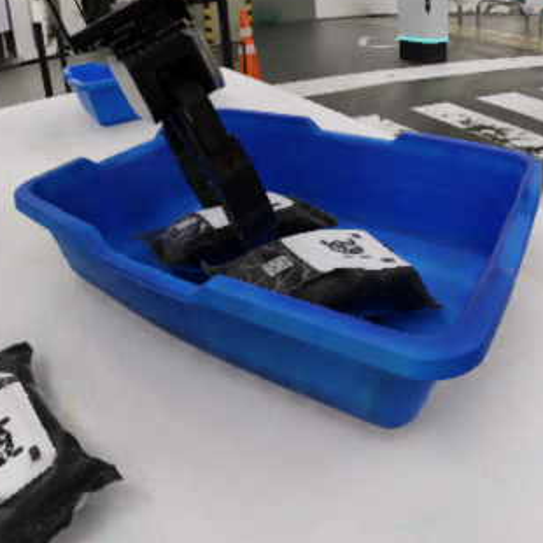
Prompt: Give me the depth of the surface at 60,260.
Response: 377 millimetres

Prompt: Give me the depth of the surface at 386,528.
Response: 183 millimetres

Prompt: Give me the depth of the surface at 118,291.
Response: 293 millimetres

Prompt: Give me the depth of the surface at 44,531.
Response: 167 millimetres

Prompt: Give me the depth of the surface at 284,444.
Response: 225 millimetres

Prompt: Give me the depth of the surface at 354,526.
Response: 185 millimetres

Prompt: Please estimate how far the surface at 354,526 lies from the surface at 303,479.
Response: 34 millimetres

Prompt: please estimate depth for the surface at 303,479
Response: 208 millimetres

